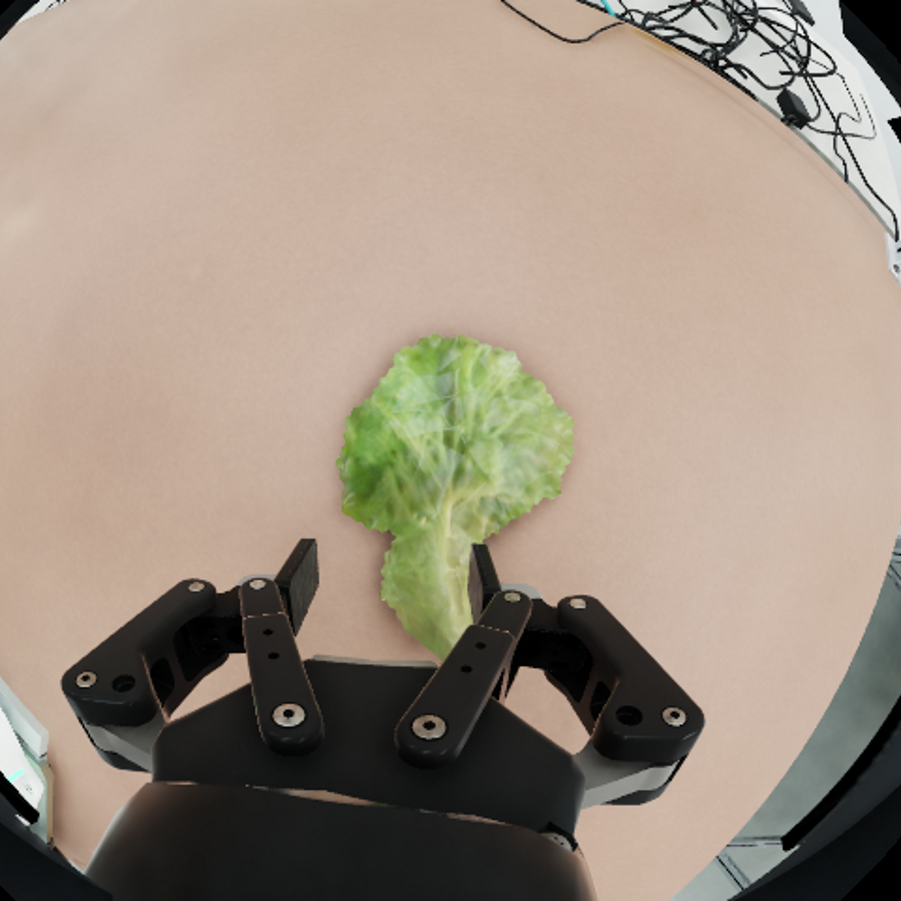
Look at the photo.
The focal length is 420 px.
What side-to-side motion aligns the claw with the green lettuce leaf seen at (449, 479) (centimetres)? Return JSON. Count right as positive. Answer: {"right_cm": 2.5}
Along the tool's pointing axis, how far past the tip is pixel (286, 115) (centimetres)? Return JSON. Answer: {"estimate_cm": 14.0}
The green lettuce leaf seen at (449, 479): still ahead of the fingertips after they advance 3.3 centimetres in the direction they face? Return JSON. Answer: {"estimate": true}
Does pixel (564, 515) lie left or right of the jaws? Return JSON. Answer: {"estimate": "right"}
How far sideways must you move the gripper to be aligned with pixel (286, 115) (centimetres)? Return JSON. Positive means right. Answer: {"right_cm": -9.5}
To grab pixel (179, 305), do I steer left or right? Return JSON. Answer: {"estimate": "left"}
